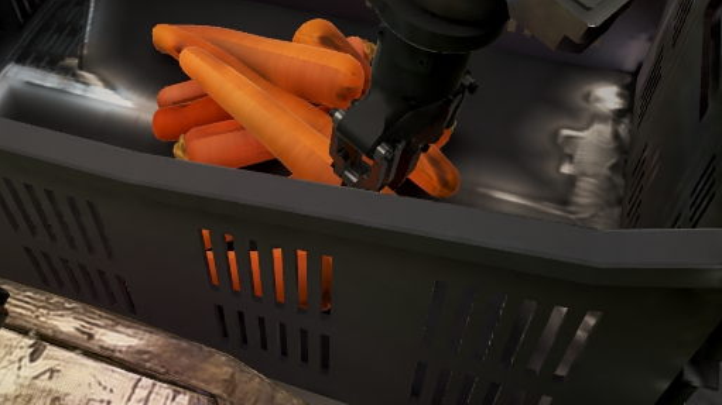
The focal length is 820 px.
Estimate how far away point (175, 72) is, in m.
0.729
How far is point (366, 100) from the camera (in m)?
0.441
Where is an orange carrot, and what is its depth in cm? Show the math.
Pixel: (226, 92)
Endpoints: (249, 131), (276, 101)
Size in pixels = sqrt((276 - 249)**2 + (131 - 101)**2) = 40 px
True size ~ 2.9 cm
Depth = focal length * true size / size in pixels = 820 * 2.9 / 40 = 59.5 cm
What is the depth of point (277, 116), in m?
0.570
